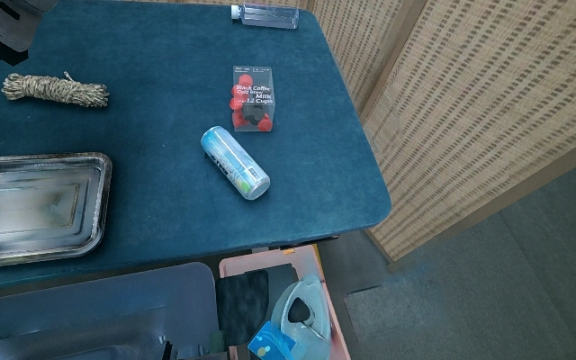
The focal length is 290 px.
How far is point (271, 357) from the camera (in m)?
0.745
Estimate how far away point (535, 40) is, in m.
0.542
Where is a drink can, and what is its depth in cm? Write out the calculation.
Position in the image: (250, 184)
Edge pixels: (206, 131), (262, 194)
Span in pixels = sqrt((262 - 206)^2 + (194 - 131)^2) = 84 px
Actual span: about 15.4 cm
Distance from the camera = focal length * actual span / span in pixels = 290 * 15.4 / 84 = 53.2 cm
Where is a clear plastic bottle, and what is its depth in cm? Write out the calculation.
Position in the image: (273, 13)
Edge pixels: (238, 12), (298, 18)
Span in pixels = sqrt((298 - 238)^2 + (18 - 12)^2) = 60 px
Actual span: about 16.1 cm
Distance from the camera = focal length * actual span / span in pixels = 290 * 16.1 / 60 = 77.8 cm
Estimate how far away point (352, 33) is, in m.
0.948
